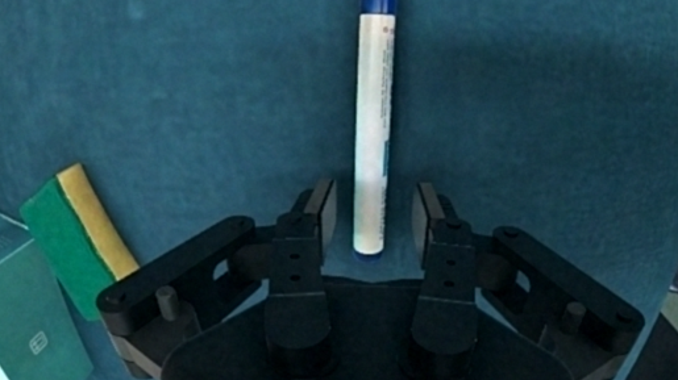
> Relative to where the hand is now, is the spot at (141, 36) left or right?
left
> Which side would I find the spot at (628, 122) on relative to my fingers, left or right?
right
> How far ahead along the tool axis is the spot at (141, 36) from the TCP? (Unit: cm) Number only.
1.8
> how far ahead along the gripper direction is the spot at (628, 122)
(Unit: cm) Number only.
1.6
